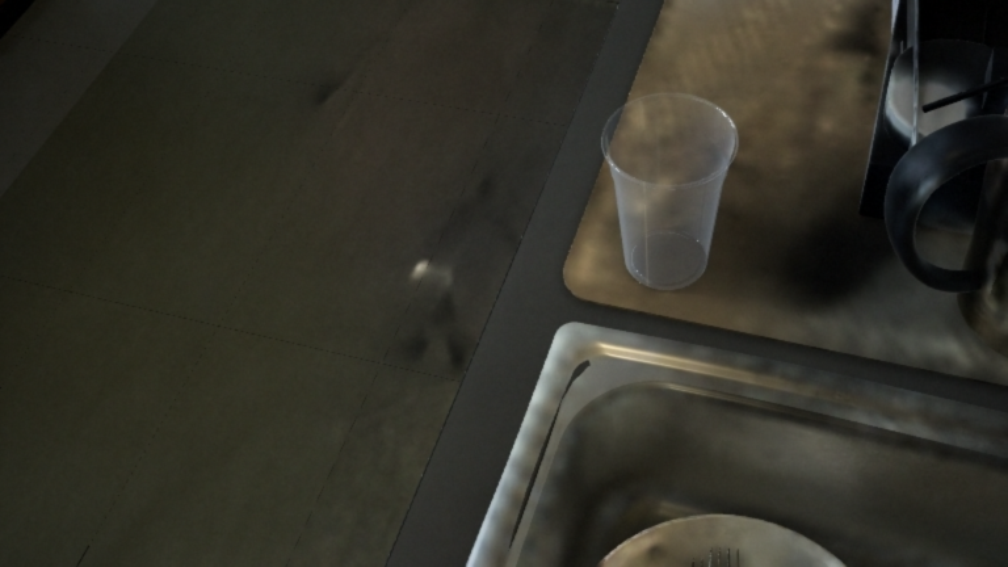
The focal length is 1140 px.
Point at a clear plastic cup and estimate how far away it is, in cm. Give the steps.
Position in the image: (664, 171)
Opposite edges: (633, 276), (682, 93)
Size in the image = √((682 - 633)² + (276 - 93)²) = 189 px
Actual size ≈ 13.2 cm
Distance = focal length · actual size / size in the image = 1140 · 13.2 / 189 = 79.6 cm
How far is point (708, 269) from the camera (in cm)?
80.9
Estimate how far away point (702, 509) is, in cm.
83.0
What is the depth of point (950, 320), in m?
0.76
